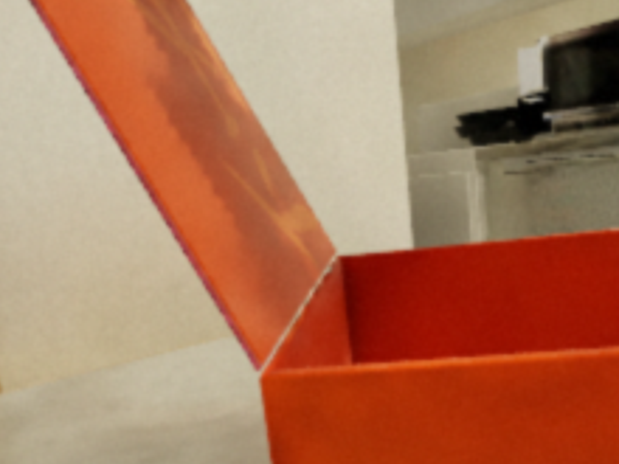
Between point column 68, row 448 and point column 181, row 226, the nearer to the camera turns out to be point column 181, row 226.
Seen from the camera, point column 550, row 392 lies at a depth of 6 inches.
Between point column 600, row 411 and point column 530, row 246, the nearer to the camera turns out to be point column 600, row 411.
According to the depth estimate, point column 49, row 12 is 6 inches from the camera.
